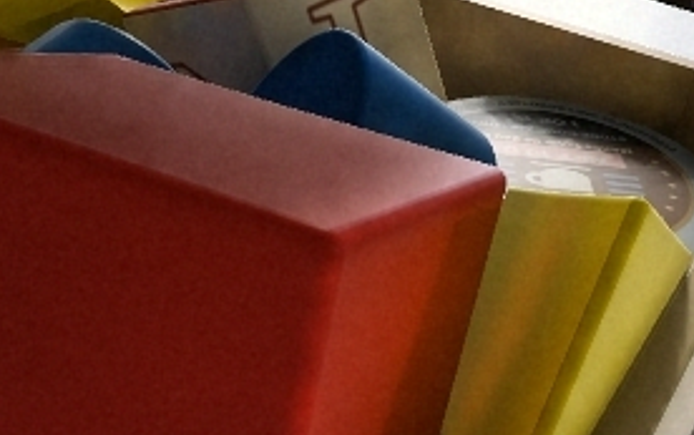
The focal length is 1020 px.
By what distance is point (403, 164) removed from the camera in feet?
0.239

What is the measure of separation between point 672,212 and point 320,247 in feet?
0.327

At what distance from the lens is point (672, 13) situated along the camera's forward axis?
37.4 centimetres

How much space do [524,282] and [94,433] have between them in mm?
46

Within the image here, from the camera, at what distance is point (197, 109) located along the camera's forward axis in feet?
0.249

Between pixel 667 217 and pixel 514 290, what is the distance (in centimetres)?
5.0

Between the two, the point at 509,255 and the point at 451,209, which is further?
the point at 509,255

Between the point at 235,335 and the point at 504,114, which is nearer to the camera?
the point at 235,335

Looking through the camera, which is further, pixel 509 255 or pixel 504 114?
pixel 504 114

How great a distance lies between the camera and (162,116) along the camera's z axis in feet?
0.230

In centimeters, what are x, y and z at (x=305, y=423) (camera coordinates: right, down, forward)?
(-0.2, 1.1, 5.5)

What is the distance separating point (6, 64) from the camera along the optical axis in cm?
7.6

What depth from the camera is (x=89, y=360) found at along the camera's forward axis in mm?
59

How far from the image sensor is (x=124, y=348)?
0.190 feet

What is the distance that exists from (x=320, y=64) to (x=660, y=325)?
0.047m

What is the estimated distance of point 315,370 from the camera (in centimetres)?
5.4

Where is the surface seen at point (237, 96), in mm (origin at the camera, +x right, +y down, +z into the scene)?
(-9, -10, 86)
